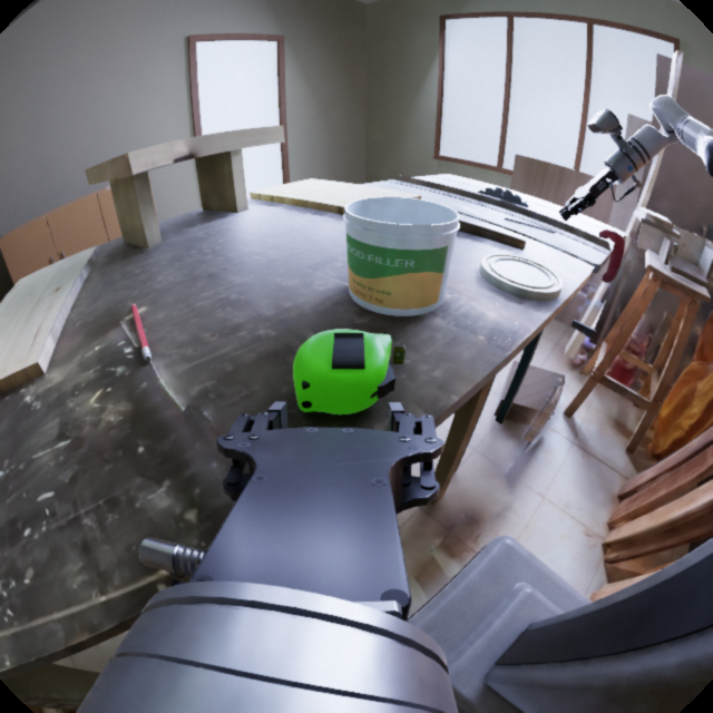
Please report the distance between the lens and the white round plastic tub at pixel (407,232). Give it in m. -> Approximately 0.252 m
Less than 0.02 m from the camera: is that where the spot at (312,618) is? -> No
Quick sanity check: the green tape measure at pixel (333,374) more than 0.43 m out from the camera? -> No
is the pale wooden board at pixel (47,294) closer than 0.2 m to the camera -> No
